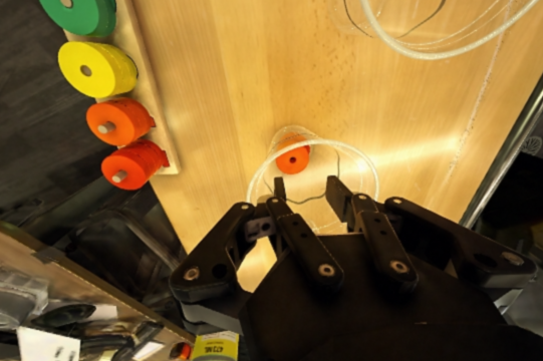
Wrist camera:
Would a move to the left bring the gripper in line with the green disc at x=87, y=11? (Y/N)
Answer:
Y
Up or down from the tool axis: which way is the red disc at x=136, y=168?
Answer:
Move up.
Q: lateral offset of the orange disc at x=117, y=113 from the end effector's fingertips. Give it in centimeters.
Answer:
15.4 centimeters left or so.
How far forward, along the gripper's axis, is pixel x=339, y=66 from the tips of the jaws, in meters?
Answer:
0.065 meters more.
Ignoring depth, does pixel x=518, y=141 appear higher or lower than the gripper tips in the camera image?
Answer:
Pixel x=518, y=141 is higher in the camera image.
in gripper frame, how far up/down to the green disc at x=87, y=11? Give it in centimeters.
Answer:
Go 12.5 centimeters up.
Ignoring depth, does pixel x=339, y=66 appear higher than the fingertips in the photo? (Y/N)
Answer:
Y.
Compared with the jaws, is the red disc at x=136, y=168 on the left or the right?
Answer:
My answer: left.
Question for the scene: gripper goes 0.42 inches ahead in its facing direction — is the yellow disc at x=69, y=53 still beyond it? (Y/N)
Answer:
Y
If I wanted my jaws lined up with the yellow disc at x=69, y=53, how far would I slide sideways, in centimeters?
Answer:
Best guess: 17.0 centimeters left.
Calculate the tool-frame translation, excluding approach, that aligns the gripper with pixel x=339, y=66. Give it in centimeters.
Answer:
It's 4.2 centimeters right and 9.7 centimeters up in the gripper's frame.
